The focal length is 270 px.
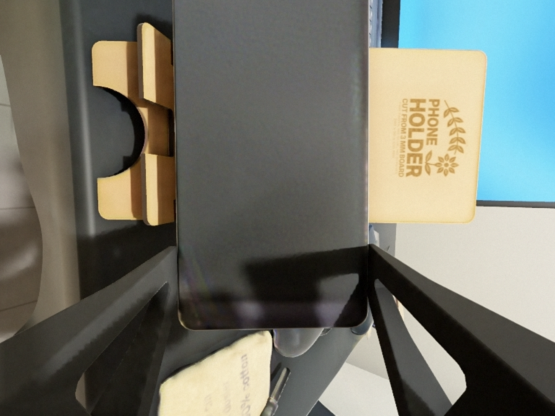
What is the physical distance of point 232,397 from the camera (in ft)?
0.691

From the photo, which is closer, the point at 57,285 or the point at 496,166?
the point at 57,285

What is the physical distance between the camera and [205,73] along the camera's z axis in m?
0.106

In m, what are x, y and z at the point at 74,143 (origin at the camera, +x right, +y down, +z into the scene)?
(-0.102, -0.032, 0.136)

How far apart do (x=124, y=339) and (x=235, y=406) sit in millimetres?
112

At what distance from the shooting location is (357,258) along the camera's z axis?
4.41 inches

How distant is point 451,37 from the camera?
1.190ft

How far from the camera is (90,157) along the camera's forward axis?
139 millimetres

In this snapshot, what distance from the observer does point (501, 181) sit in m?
0.360

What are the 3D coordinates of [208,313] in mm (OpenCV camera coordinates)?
(-29, 44, 112)

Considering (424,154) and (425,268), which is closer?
(424,154)

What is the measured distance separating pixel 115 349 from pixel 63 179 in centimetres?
10.0

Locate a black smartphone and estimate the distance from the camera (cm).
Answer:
(300, 166), 10.9 cm

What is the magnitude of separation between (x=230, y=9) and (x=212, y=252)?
0.095 meters

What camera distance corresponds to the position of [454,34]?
0.361 m

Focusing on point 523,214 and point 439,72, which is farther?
point 523,214

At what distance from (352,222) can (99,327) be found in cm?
9.0

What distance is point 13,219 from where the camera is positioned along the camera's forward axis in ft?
2.237
